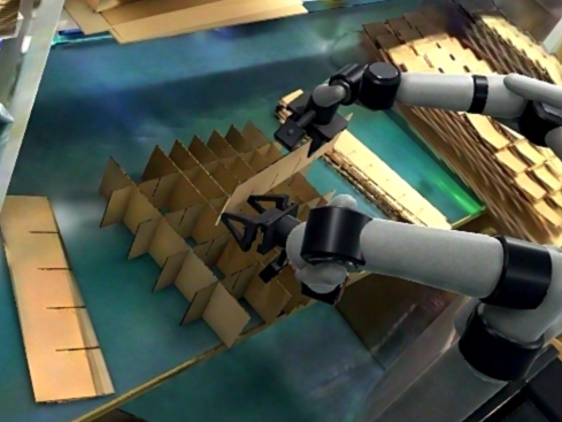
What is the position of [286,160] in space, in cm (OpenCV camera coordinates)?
(1.1, -9.5, 149.7)

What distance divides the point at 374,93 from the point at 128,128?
0.68m

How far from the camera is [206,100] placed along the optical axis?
1.98 metres

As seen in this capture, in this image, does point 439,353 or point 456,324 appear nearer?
point 456,324

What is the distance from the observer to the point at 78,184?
1585 millimetres

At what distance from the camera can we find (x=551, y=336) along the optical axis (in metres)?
1.08

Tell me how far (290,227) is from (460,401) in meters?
0.40

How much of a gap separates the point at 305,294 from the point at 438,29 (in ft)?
4.99

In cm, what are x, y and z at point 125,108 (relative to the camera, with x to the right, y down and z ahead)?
(-35.6, -23.5, 181.5)

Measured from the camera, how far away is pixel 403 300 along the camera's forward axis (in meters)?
2.70

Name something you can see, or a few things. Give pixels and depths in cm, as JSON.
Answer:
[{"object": "slotted strip", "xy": [45, 338], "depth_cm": 129.6}]

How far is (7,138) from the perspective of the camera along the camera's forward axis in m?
1.11

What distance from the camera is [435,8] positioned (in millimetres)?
2526

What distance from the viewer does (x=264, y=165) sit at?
1.75 metres

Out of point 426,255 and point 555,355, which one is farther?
point 555,355

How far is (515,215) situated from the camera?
216.5 cm

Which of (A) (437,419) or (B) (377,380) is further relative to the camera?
(B) (377,380)

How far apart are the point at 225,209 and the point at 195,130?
0.53 metres
